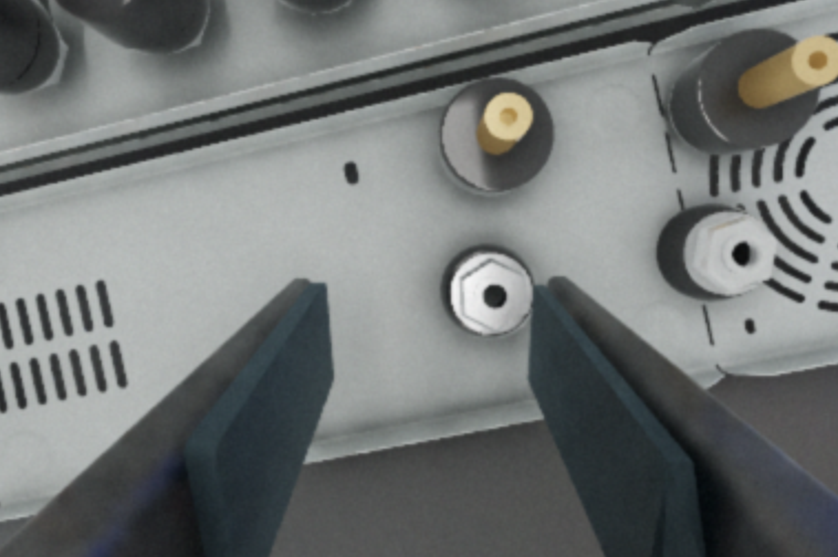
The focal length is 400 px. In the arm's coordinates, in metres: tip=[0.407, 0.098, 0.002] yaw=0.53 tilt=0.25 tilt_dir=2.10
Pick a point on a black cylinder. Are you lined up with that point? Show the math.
Black cylinder: at (3, 29)
Spot straight below the gripper: (426, 296)
Offset right in the picture: about -0.102 m
Offset up in the picture: about 0.070 m
Picture right, in the arm's axes = (cos(yaw), sin(yaw)) = (cos(0.53), sin(0.53)) = (0.863, 0.506)
Picture up, in the arm's axes = (-sin(yaw), cos(yaw)) = (-0.506, 0.863)
Move = offset right * picture right + offset up * picture up = -0.102 * (0.863, 0.506) + 0.070 * (-0.506, 0.863) = (-0.123, 0.009) m
New position = tip + move = (0.407, 0.098) + (-0.123, 0.009) = (0.284, 0.107) m
Length of the move = sqrt((-0.123)^2 + 0.009^2) = 0.123 m
Lined up (within 0.02 m)? 0.123 >= 0.02, so no
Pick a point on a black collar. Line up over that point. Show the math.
Black collar: at (480, 319)
Spot straight below the gripper: (426, 296)
Offset right in the picture: about 0.015 m
Offset up in the picture: about -0.006 m
Picture right, in the arm's axes = (cos(yaw), sin(yaw)) = (cos(0.53), sin(0.53)) = (0.863, 0.506)
Picture up, in the arm's axes = (-sin(yaw), cos(yaw)) = (-0.506, 0.863)
Move = offset right * picture right + offset up * picture up = 0.015 * (0.863, 0.506) + (-0.006) * (-0.506, 0.863) = (0.016, 0.002) m
New position = tip + move = (0.407, 0.098) + (0.016, 0.002) = (0.423, 0.100) m
Length of the move = sqrt(0.016^2 + 0.002^2) = 0.016 m
Lined up to begin with (within 0.02 m)? 0.016 < 0.02, so yes
